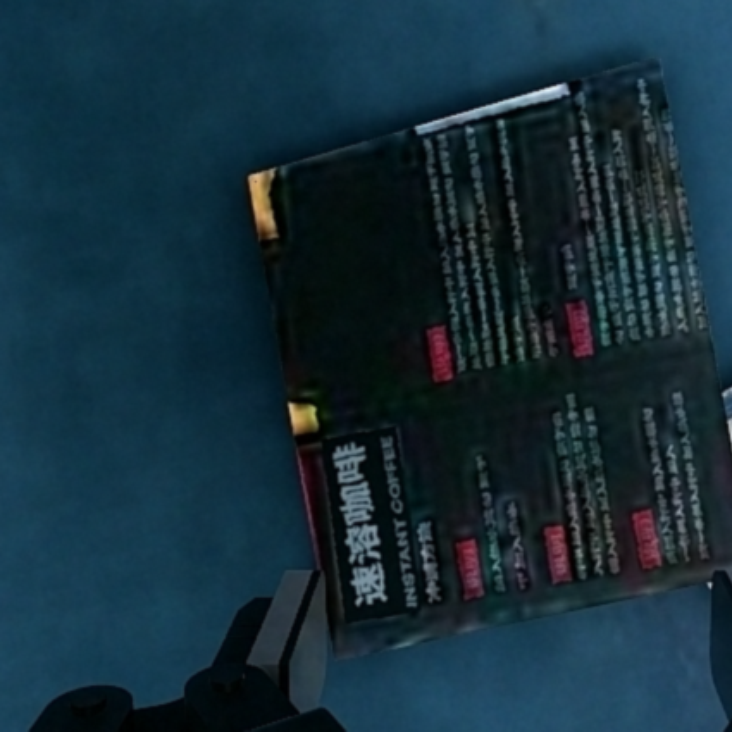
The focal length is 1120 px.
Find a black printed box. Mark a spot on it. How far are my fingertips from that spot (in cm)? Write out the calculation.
Where the fingertips would meet: pixel (518, 614), depth ≈ 21.0 cm
Black printed box: pixel (440, 391), depth ≈ 30.3 cm
Ahead = object depth - fingertip depth = 30.3 - 21.0 = 9.3 cm
Right of the fingertips ≈ -1.8 cm
Down from the fingertips ≈ -2.9 cm
Straight-line distance = √(ahead² + right² + down²) = √(9.3² + (-1.8)² + (-2.9)²) = 9.9 cm
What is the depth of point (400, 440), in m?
0.30
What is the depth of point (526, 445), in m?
0.30
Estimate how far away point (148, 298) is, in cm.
32.6
